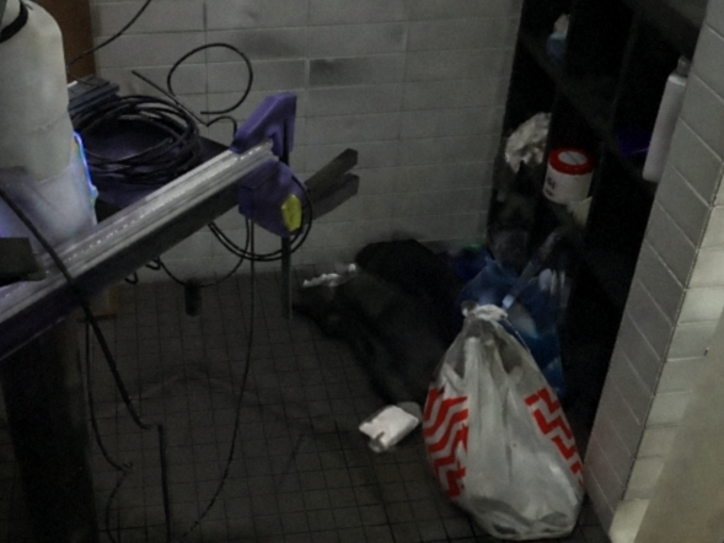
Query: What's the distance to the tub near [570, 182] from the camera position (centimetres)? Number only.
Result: 216
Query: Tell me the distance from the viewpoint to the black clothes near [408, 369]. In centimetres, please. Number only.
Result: 221
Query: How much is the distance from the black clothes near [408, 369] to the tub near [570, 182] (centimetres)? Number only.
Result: 52
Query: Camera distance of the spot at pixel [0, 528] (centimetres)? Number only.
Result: 184
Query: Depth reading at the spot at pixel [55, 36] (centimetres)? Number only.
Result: 89
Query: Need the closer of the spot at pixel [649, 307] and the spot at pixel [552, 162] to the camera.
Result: spot at pixel [649, 307]
